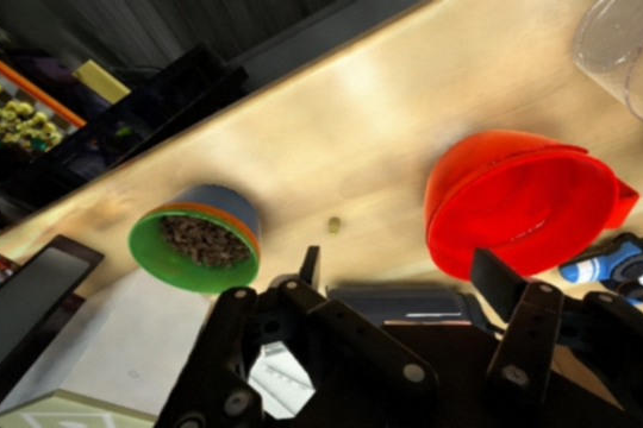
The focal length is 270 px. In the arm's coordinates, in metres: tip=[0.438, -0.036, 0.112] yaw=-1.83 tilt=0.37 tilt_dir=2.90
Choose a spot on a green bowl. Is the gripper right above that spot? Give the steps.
Green bowl: at (153, 249)
Where the gripper would land: (374, 155)
Offset right in the image ≈ -0.226 m
Offset up in the image ≈ -0.085 m
Image right, in the arm's axes = (cos(yaw), sin(yaw)) = (cos(-1.83), sin(-1.83)) = (-0.256, -0.967)
Image up, in the arm's axes = (-sin(yaw), cos(yaw)) = (0.967, -0.256)
Move = offset right × image right + offset up × image up = -0.226 × (-0.256, -0.967) + (-0.085) × (0.967, -0.256) = (-0.024, 0.240) m
Goal = tip + move = (0.438, -0.036) + (-0.024, 0.240) = (0.414, 0.204) m
Length of the move = √((-0.024)² + 0.240²) = 0.241 m
Lined up (within 0.02 m)? 0.241 ≥ 0.02, so no
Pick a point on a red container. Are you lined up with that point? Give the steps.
Red container: at (492, 194)
Where the gripper would land: (374, 155)
Offset right in the image ≈ 0.103 m
Offset up in the image ≈ -0.017 m
Image right, in the arm's axes = (cos(yaw), sin(yaw)) = (cos(-1.83), sin(-1.83)) = (-0.256, -0.967)
Image up, in the arm's axes = (-sin(yaw), cos(yaw)) = (0.967, -0.256)
Move = offset right × image right + offset up × image up = 0.103 × (-0.256, -0.967) + (-0.017) × (0.967, -0.256) = (-0.043, -0.095) m
Goal = tip + move = (0.438, -0.036) + (-0.043, -0.095) = (0.395, -0.131) m
Length of the move = √((-0.043)² + (-0.095)²) = 0.104 m
Lined up (within 0.02 m)? 0.104 ≥ 0.02, so no
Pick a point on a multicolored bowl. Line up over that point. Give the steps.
Multicolored bowl: at (206, 208)
Where the gripper would land: (374, 155)
Offset right in the image ≈ -0.150 m
Offset up in the image ≈ -0.025 m
Image right, in the arm's axes = (cos(yaw), sin(yaw)) = (cos(-1.83), sin(-1.83)) = (-0.256, -0.967)
Image up, in the arm's axes = (-sin(yaw), cos(yaw)) = (0.967, -0.256)
Move = offset right × image right + offset up × image up = -0.150 × (-0.256, -0.967) + (-0.025) × (0.967, -0.256) = (0.014, 0.151) m
Goal = tip + move = (0.438, -0.036) + (0.014, 0.151) = (0.452, 0.115) m
Length of the move = √(0.014² + 0.151²) = 0.152 m
Lined up to begin with (within 0.02 m)? 0.152 ≥ 0.02, so no
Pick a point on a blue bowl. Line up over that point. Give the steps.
Blue bowl: at (219, 196)
Where the gripper would land: (374, 155)
Offset right in the image ≈ -0.150 m
Offset up in the image ≈ -0.032 m
Image right, in the arm's axes = (cos(yaw), sin(yaw)) = (cos(-1.83), sin(-1.83)) = (-0.256, -0.967)
Image up, in the arm's axes = (-sin(yaw), cos(yaw)) = (0.967, -0.256)
Move = offset right × image right + offset up × image up = -0.150 × (-0.256, -0.967) + (-0.032) × (0.967, -0.256) = (0.007, 0.153) m
Goal = tip + move = (0.438, -0.036) + (0.007, 0.153) = (0.445, 0.117) m
Length of the move = √(0.007² + 0.153²) = 0.153 m
Lined up to begin with (within 0.02 m)? 0.153 ≥ 0.02, so no
